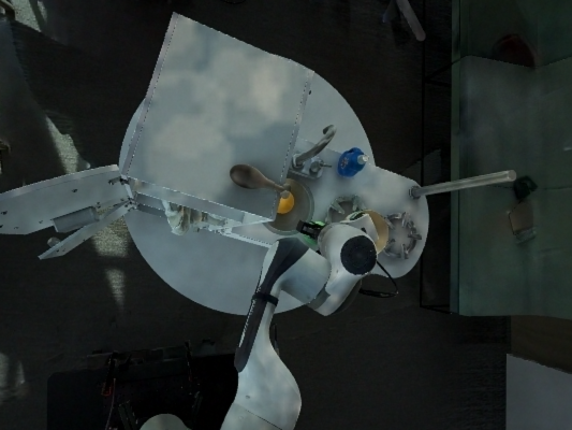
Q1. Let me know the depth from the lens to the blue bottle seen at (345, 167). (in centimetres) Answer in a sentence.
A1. From the viewpoint of this photo, the blue bottle seen at (345, 167) is 111.8 centimetres away.

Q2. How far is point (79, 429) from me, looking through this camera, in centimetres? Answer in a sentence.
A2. In this image, the depth of point (79, 429) is roughly 125.8 centimetres.

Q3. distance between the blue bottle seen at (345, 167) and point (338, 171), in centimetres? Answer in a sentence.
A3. A string stretched from the blue bottle seen at (345, 167) to point (338, 171) would measure 4.0 centimetres.

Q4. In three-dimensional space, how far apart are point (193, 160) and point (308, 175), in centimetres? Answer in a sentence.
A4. The 3D distance between point (193, 160) and point (308, 175) comes to 50.0 centimetres.

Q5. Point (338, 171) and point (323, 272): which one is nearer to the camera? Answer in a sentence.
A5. Measured from the camera, the closer of point (338, 171) and point (323, 272) is point (323, 272).

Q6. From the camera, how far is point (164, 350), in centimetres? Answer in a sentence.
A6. Measured from the camera, point (164, 350) is 201.5 centimetres away.

